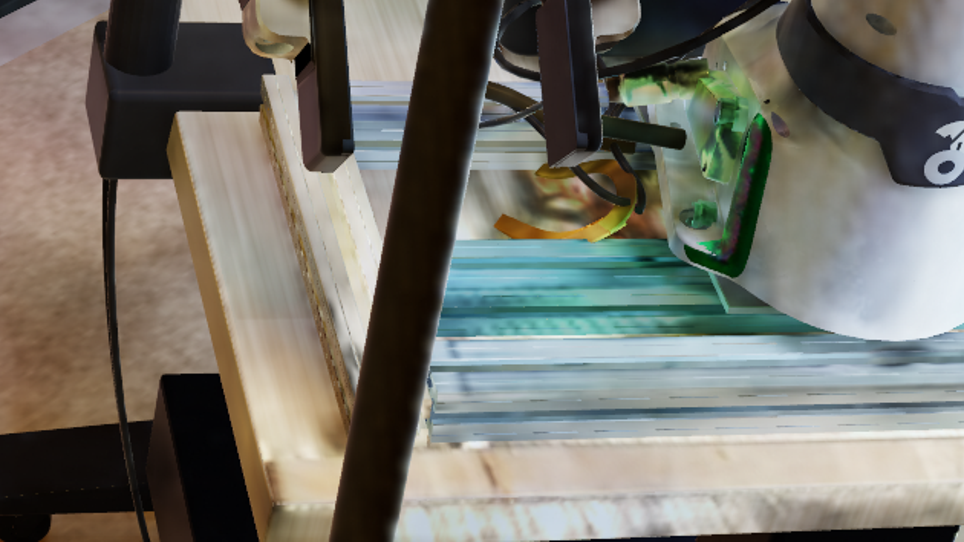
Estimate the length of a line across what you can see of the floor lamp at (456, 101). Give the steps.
Actual size ~ 1.5 cm
Opposite edges: (411, 92), (481, 107)
Apparent size = sqrt((481 - 411)**2 + (107 - 92)**2) = 72 px
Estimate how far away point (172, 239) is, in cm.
255.4
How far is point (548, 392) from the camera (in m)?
1.299
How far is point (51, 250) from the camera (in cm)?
251.5
